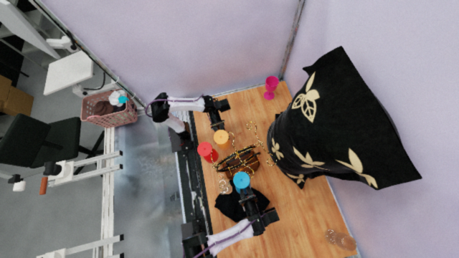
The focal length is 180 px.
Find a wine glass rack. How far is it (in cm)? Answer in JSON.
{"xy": [249, 158], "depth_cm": 108.2}
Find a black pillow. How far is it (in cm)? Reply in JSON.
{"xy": [338, 105], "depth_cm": 57.3}
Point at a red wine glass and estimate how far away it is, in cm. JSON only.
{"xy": [204, 150], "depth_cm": 91.8}
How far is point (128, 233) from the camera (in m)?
1.034
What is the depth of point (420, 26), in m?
0.442
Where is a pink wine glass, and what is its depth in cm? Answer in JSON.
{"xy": [270, 87], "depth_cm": 115.0}
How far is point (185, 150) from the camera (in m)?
1.181
